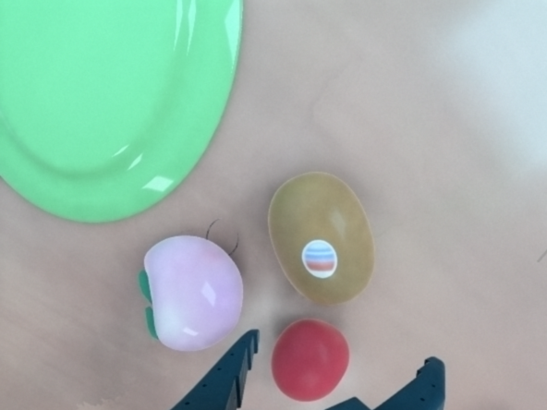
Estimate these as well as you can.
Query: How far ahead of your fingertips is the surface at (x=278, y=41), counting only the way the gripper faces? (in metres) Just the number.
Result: 0.065
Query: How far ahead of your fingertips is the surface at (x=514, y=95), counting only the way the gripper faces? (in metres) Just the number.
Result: 0.070
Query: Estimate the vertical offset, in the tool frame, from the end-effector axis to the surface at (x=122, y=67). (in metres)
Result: up: 0.135
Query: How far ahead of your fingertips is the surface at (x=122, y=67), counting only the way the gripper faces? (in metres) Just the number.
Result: 0.043
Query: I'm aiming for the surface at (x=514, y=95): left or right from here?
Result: right
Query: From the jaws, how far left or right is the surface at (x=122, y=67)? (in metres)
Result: left: 0.090
